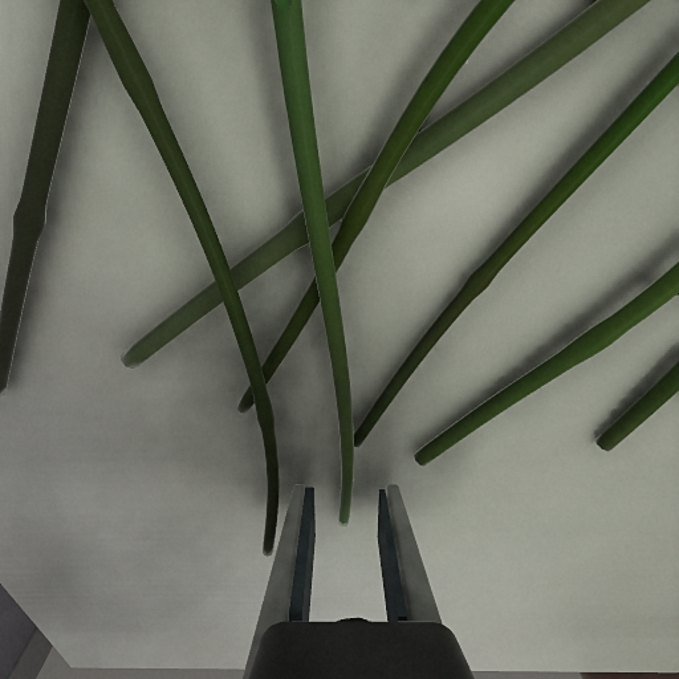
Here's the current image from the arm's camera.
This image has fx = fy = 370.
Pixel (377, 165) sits 0.07 meters from the camera.
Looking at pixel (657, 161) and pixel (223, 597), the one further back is pixel (223, 597).
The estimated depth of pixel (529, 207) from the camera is 0.08 meters.
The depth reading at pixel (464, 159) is 0.08 meters.
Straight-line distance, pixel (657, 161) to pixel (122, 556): 0.22 meters.
